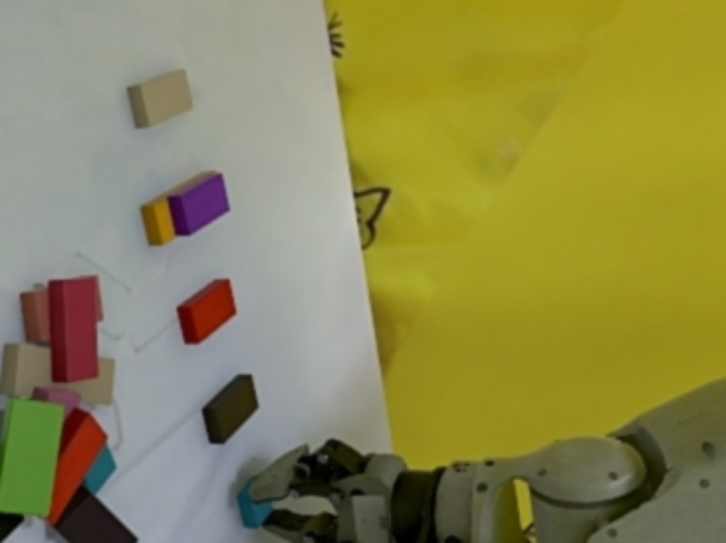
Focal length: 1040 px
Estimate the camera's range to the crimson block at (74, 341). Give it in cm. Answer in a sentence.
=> The camera is 58.8cm from the crimson block at (74, 341).
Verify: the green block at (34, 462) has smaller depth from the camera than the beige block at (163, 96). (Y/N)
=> Y
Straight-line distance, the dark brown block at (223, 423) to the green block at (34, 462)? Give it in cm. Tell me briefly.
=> Close to 23.0cm.
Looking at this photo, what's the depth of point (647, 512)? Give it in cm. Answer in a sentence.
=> It's about 65.5cm away.
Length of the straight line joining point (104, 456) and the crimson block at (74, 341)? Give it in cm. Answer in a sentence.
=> I'd say 8.5cm.
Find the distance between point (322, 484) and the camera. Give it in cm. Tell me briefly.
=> Looks like 76.0cm.
